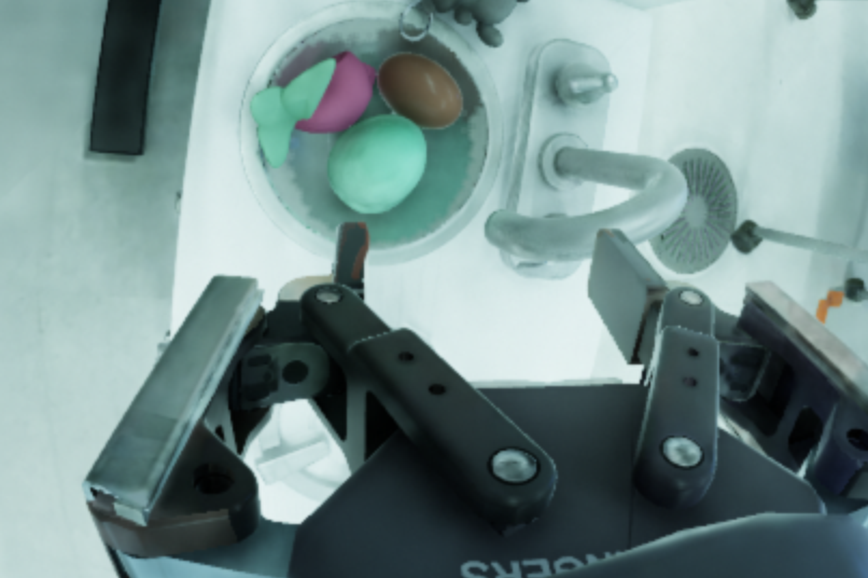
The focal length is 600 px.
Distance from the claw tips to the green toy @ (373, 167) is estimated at 19 centimeters.
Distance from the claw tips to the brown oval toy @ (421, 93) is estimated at 21 centimeters.
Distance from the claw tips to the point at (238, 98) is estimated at 21 centimeters.
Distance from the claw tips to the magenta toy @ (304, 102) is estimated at 20 centimeters.
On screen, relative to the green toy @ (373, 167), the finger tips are lower.
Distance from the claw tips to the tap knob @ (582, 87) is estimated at 19 centimeters.
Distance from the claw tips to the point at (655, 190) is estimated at 12 centimeters.
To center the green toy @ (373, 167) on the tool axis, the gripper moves 3 centimeters left and 4 centimeters down.
